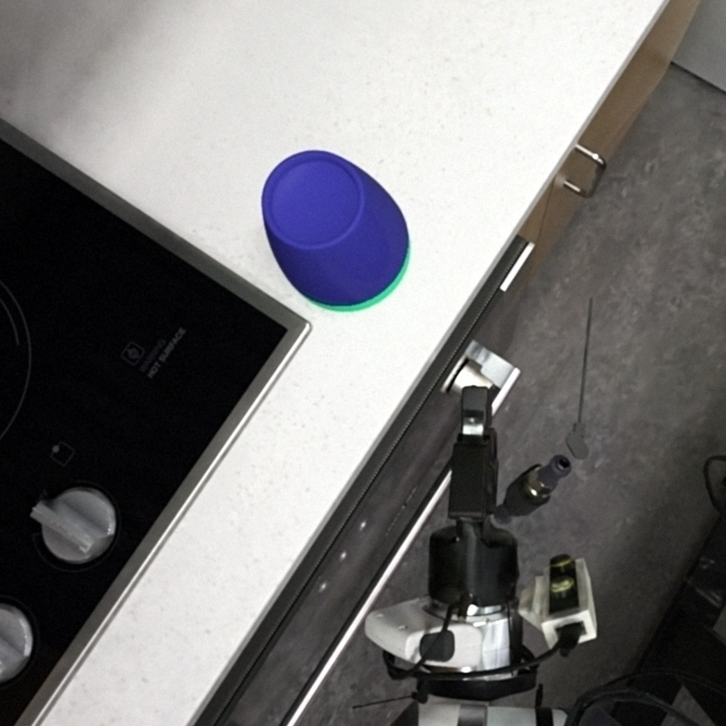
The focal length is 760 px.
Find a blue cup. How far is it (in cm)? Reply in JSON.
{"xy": [335, 226], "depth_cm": 37.1}
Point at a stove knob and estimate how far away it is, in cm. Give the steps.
Position in the image: (84, 508)
Edges: (44, 541), (113, 505)
Size in pixels = √((113 − 44)² + (541 − 505)²) = 78 px
True size ≈ 4.1 cm
Distance = focal length × true size / size in pixels = 760 × 4.1 / 78 = 39.9 cm
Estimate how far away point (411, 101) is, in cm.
47.6
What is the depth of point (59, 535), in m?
0.41
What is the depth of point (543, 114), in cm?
47.4
